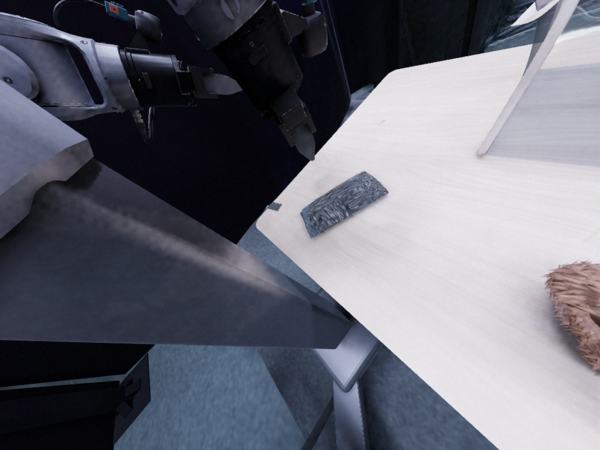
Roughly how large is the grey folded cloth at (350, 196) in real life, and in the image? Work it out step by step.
True size ≈ 15.6 cm
Opposite edges: (304, 224), (377, 180)
Apparent size = √((377 − 304)² + (224 − 180)²) = 85 px
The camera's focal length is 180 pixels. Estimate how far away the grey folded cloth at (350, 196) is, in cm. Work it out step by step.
Depth = focal length × true size ÷ apparent size = 180 × 15.6 ÷ 85 = 33.0 cm
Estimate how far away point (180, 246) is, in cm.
14.8
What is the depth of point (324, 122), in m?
1.403
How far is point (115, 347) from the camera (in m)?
1.106
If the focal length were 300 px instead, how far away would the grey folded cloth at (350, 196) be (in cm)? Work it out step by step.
Depth = focal length × true size ÷ apparent size = 300 × 15.6 ÷ 85 = 55.1 cm
